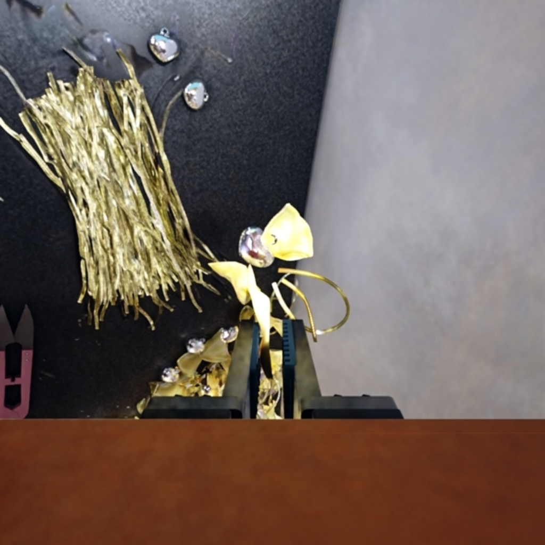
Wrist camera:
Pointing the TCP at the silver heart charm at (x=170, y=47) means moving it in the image up.
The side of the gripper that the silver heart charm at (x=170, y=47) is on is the left.
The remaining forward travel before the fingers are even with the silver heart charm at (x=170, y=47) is 9.3 centimetres.
